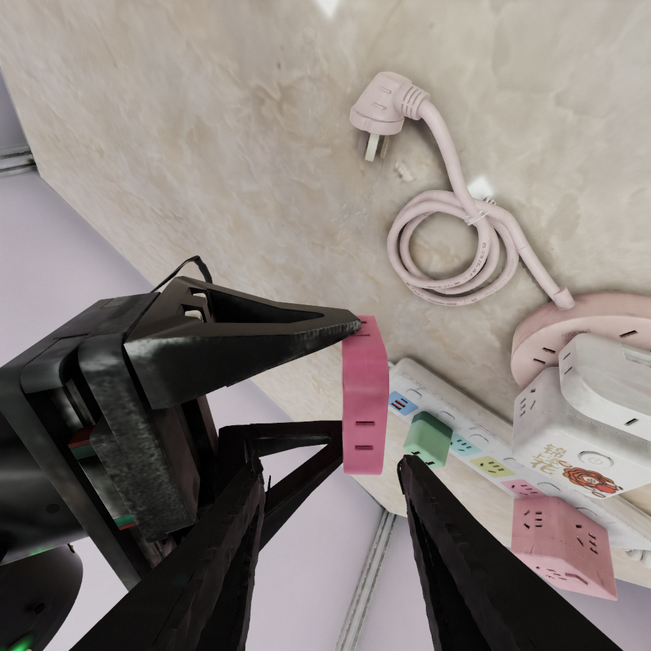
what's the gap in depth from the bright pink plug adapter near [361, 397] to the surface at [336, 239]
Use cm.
16.8 cm

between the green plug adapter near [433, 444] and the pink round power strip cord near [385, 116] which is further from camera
the green plug adapter

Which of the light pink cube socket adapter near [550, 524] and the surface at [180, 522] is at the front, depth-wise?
the surface at [180, 522]

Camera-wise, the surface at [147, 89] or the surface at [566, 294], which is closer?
the surface at [566, 294]

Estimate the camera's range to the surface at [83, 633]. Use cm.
40.0 cm

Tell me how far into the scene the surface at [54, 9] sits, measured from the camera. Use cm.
26.5 cm

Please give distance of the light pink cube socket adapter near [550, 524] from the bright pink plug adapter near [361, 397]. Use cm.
33.1 cm

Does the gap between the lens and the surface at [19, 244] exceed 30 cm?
yes

